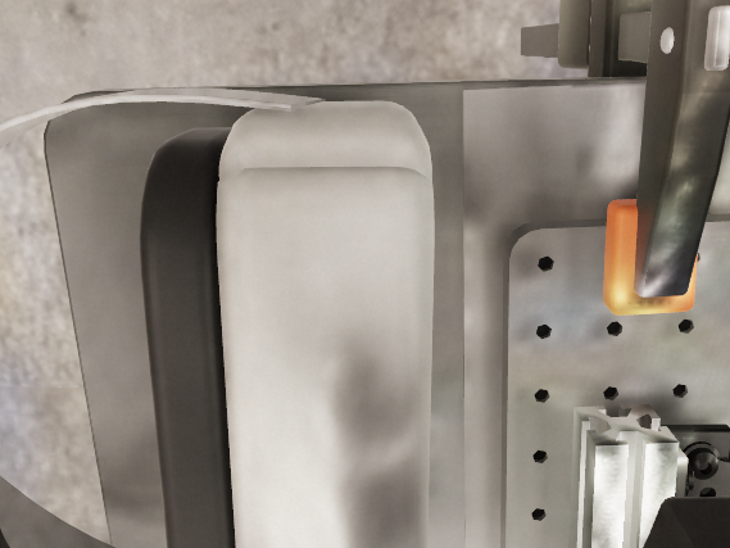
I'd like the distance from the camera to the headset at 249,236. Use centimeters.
17.6 centimetres
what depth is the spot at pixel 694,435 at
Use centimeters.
27.4 centimetres
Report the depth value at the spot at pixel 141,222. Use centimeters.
18.2 centimetres
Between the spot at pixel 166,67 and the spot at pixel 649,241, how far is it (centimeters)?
111.5 centimetres
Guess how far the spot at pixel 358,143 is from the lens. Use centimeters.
18.3 centimetres
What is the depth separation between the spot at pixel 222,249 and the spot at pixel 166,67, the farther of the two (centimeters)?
103.1 centimetres
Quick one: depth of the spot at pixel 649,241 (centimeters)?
22.8 centimetres
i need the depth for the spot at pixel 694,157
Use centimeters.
21.1 centimetres
